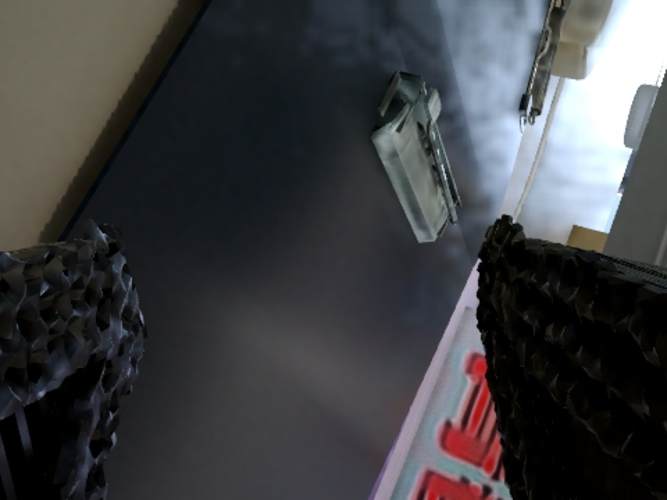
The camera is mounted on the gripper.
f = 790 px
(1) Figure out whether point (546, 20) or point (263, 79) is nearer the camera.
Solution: point (263, 79)
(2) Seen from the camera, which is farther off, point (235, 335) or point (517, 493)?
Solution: point (235, 335)
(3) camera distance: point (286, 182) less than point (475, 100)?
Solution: yep
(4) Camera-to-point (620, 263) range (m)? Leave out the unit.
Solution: 0.069
